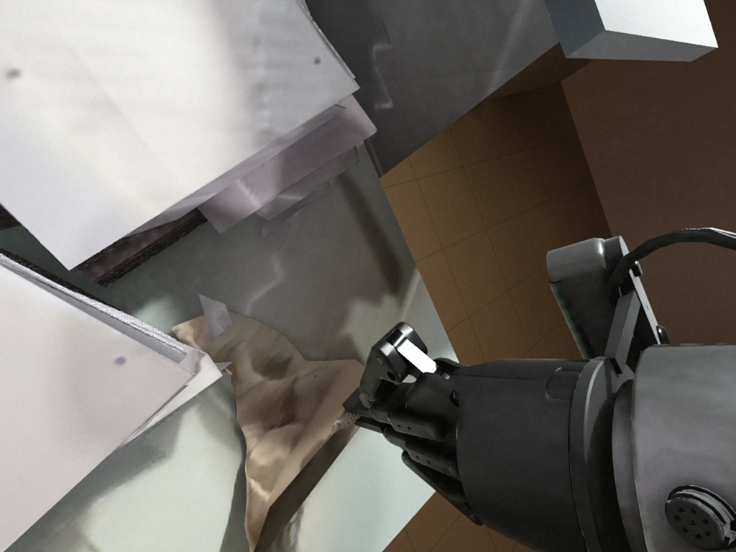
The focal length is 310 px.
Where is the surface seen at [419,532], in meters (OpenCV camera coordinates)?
(0.198, 0.988, 1.191)

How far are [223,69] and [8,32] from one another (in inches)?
3.70

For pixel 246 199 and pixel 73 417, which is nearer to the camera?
pixel 73 417

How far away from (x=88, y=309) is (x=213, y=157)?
11.0 centimetres

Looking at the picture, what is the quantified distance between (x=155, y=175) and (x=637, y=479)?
9.72 inches

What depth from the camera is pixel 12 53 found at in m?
0.150

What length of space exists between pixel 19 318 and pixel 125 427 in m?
0.070

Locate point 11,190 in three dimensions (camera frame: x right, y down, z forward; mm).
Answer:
(-179, -43, 155)

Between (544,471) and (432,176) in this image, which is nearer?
(544,471)

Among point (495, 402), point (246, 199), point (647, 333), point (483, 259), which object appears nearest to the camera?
point (495, 402)

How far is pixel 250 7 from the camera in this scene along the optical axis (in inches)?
7.60

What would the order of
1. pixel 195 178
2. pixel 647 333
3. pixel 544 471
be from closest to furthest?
pixel 544 471
pixel 647 333
pixel 195 178

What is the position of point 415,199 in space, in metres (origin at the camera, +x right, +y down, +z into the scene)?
(0.219, -0.351, 1.416)

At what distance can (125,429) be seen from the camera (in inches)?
6.26

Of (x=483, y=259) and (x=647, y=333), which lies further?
(x=483, y=259)

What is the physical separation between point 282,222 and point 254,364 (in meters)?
0.141

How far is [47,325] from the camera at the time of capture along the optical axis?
0.137m

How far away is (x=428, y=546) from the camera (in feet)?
3.941

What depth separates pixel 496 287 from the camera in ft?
5.304

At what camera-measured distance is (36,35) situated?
152mm

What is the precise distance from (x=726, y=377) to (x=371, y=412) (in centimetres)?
17.0

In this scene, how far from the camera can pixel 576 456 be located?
9.4 centimetres

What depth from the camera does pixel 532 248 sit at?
1.830 meters
